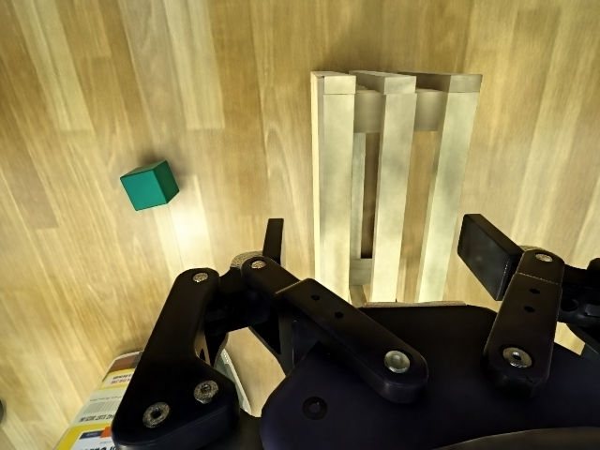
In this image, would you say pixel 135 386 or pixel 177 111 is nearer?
pixel 135 386

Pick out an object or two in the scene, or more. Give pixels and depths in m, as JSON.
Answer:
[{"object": "wooden crate", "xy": [342, 264], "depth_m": 0.155}, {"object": "small green cube", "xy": [149, 178], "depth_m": 0.228}]

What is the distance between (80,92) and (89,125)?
22 millimetres

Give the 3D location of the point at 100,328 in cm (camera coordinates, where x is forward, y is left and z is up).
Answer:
(31.9, 18.9, -9.8)

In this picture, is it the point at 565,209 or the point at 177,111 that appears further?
the point at 565,209

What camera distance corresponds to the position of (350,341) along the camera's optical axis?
0.075 m

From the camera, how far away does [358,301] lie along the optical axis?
247 millimetres

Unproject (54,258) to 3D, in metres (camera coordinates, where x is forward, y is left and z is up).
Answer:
(0.287, 0.209, -0.028)

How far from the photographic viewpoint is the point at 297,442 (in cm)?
6.2

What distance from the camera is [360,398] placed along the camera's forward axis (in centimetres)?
7.0

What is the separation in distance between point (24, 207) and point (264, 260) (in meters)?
0.258

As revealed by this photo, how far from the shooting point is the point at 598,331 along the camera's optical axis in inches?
4.39

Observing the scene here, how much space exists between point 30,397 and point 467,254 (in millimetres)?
457

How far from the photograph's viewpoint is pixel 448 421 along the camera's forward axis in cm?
6.5

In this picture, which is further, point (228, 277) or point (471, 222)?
point (471, 222)

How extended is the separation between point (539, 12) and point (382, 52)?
95mm

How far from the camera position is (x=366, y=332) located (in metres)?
0.077

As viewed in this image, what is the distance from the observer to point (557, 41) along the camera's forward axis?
0.211 m
